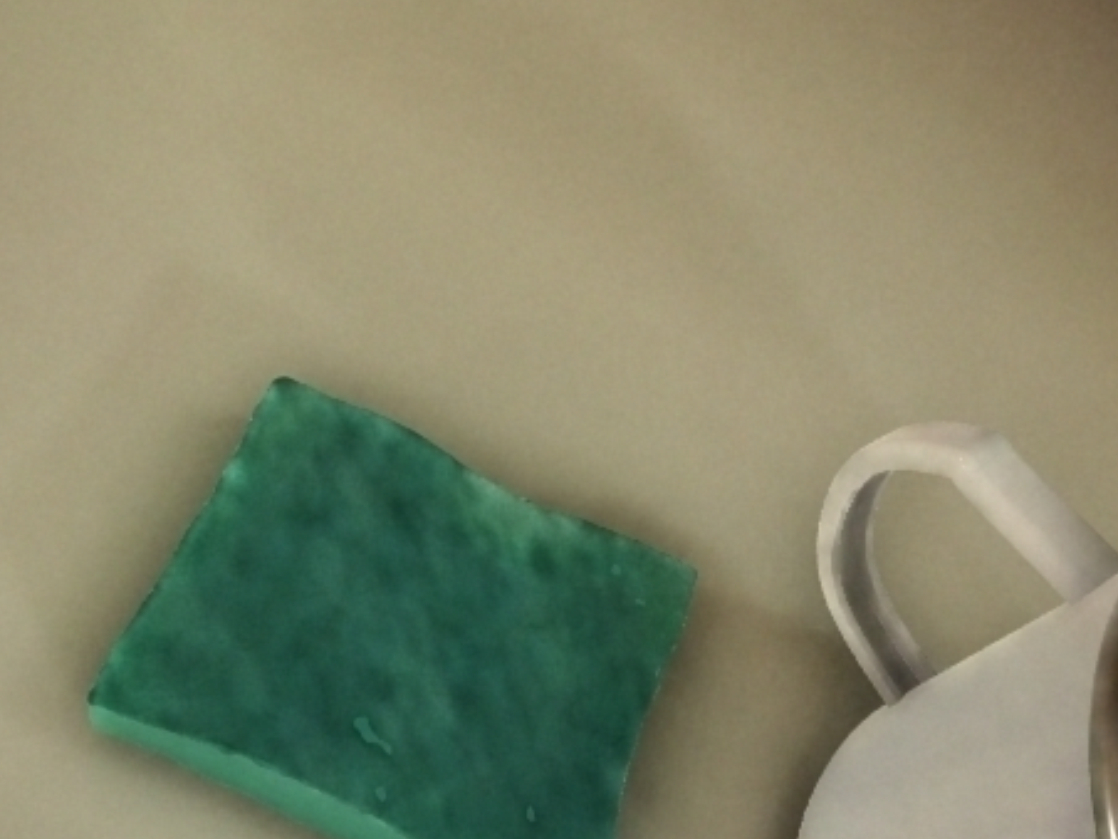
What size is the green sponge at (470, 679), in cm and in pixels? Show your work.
Real span ≈ 7.6 cm
Edge pixels: (178, 544), (632, 754)
Span in pixels = sqrt((632 - 178)^2 + (754 - 544)^2) = 500 px
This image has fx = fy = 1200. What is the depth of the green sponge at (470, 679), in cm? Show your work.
Depth = focal length * real span / span in pixels = 1200 * 7.6 / 500 = 18.2 cm
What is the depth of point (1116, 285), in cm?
28.8
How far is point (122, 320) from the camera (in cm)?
22.1
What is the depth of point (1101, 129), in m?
0.315
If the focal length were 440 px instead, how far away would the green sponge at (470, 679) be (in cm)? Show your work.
Depth = focal length * real span / span in pixels = 440 * 7.6 / 500 = 6.7 cm
